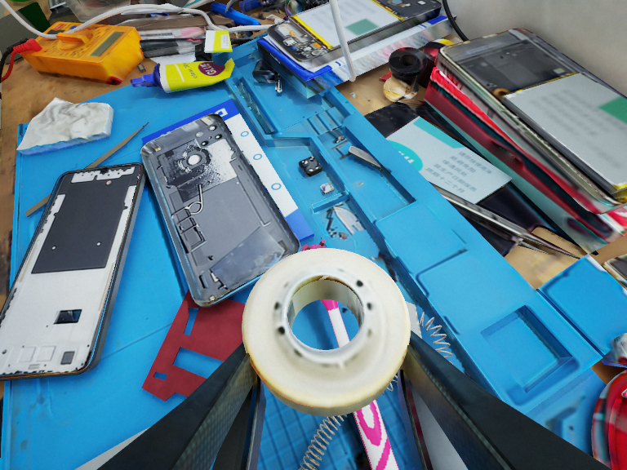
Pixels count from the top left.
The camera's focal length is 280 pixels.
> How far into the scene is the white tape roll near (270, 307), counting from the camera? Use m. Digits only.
0.091
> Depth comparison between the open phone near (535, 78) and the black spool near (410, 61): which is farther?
black spool
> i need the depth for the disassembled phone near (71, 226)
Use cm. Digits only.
21.5
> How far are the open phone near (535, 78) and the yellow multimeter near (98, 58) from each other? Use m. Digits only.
0.409
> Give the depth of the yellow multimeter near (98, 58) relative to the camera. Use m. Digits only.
0.299
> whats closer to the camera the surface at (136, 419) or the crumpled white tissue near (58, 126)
surface at (136, 419)
